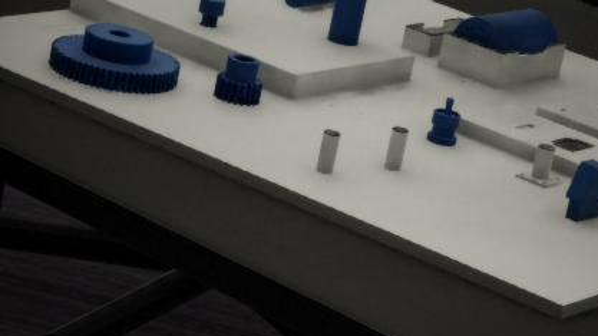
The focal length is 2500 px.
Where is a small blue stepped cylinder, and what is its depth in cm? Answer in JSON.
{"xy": [445, 127], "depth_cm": 120.3}
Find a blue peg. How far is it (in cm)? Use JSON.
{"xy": [346, 32], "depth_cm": 129.5}
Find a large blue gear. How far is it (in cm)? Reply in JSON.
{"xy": [145, 66], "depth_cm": 119.6}
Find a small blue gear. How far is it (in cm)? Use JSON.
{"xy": [231, 89], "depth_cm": 119.9}
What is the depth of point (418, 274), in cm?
103.7
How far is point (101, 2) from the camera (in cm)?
128.9
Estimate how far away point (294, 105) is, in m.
1.221
